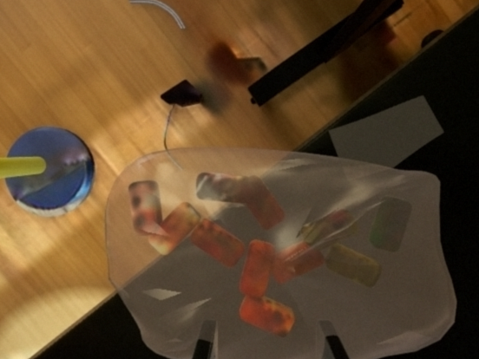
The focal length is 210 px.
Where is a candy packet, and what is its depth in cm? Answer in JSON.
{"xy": [297, 223], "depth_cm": 8.1}
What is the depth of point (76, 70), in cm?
78.1
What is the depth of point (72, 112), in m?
0.789
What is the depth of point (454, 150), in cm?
9.9
